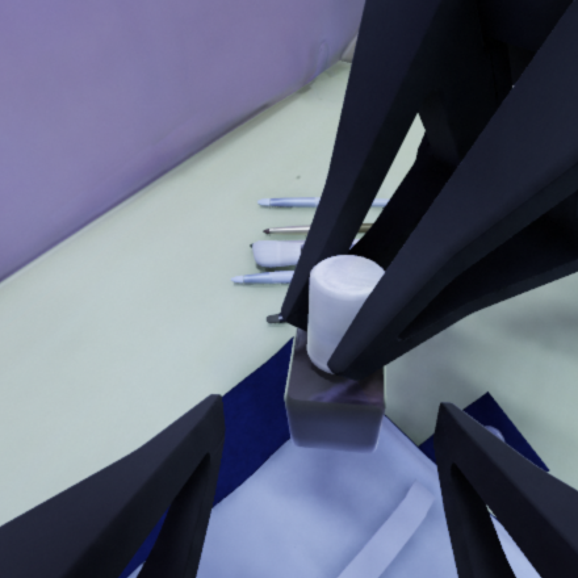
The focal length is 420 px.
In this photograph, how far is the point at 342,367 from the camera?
0.293 ft

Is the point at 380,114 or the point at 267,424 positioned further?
the point at 267,424

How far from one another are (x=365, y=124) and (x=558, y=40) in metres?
0.034

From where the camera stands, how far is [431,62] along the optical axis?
0.265 ft

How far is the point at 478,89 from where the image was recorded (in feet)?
0.315

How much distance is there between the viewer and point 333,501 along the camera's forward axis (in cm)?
19.0

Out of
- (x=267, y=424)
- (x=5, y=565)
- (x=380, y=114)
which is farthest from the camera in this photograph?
(x=267, y=424)

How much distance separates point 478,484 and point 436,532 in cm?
12.3

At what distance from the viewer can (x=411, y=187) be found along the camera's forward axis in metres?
0.119

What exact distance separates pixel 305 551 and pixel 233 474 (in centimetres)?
4.5

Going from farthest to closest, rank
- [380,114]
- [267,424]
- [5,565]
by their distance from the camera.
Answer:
1. [267,424]
2. [380,114]
3. [5,565]

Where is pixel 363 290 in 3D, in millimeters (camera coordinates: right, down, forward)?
(15, 1, 85)

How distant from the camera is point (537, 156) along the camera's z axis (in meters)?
0.063

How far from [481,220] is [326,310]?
3.5 cm

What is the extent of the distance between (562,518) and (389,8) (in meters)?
0.090

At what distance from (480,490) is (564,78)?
72 mm

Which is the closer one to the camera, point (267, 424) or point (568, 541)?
point (568, 541)

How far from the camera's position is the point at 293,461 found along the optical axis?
20.1cm

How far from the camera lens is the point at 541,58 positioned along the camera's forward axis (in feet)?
0.204

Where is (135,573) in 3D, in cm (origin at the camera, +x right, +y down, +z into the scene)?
(-6.1, 11.6, 17.4)

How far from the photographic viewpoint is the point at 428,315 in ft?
0.314

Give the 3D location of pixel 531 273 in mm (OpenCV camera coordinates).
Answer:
(56, -3, 95)
